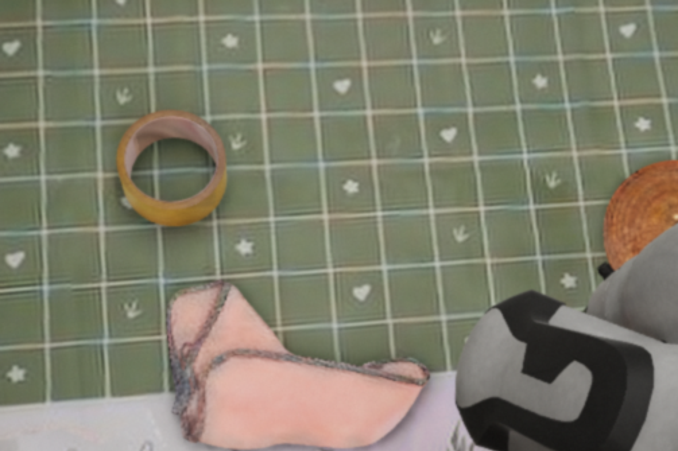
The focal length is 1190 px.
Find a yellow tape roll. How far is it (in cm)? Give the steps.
Location: (188, 127)
Opposite edges: (171, 110), (171, 225)
Size in the image = 225 − 110 = 115 px
Physical size ≈ 10.0 cm
Distance = focal length × physical size / size in the image = 1190 × 10.0 / 115 = 103.5 cm
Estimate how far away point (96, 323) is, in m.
1.012
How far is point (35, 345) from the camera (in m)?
1.000
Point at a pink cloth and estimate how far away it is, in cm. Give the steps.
Location: (287, 399)
Opposite edges: (168, 345), (384, 434)
Size in the image = √((384 − 168)² + (434 − 345)²) = 234 px
Physical size ≈ 19.8 cm
Distance = focal length × physical size / size in the image = 1190 × 19.8 / 234 = 100.7 cm
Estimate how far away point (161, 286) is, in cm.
102.9
